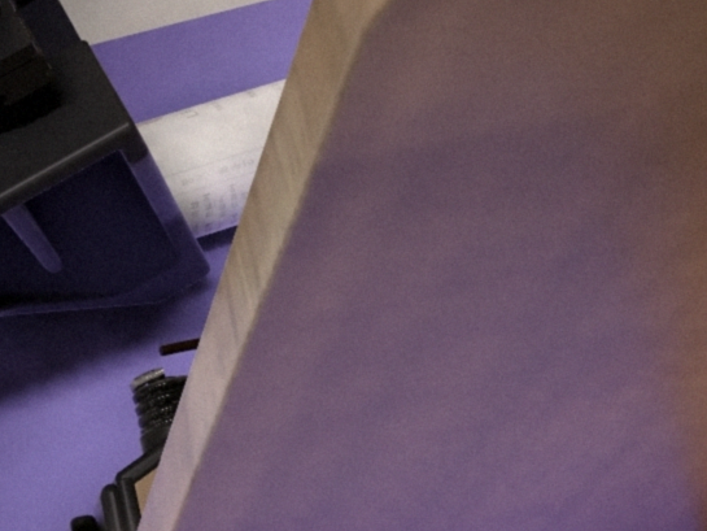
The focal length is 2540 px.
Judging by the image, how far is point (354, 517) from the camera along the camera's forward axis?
13.54 inches

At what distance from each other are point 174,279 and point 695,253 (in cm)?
21.4

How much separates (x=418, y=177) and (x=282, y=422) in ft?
0.240

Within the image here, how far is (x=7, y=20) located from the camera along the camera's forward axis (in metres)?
0.388

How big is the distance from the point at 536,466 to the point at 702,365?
0.129ft

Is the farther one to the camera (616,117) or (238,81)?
(238,81)

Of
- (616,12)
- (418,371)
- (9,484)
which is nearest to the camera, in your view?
(616,12)

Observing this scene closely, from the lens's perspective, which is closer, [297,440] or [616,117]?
[616,117]

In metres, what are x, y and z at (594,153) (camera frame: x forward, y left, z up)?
(0.225, -0.021, 0.010)

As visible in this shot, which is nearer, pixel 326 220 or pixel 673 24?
pixel 673 24

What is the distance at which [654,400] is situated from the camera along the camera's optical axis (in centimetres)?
32.2

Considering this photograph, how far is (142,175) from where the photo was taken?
410 mm

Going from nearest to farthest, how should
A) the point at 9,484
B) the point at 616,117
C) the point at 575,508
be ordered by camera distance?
the point at 616,117 → the point at 575,508 → the point at 9,484

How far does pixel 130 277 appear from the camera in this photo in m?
0.458

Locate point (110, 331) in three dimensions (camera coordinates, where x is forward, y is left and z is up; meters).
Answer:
(0.469, 0.045, -0.012)

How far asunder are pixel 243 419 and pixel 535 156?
0.234 feet

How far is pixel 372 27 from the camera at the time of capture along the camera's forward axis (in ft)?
0.610

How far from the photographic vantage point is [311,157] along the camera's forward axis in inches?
8.26

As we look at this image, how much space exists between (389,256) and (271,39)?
0.949 ft

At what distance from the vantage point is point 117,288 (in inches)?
18.05

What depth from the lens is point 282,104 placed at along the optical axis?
217 millimetres

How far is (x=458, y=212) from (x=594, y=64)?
0.102ft

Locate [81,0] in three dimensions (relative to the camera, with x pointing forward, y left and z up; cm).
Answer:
(53.0, 5.7, 5.5)
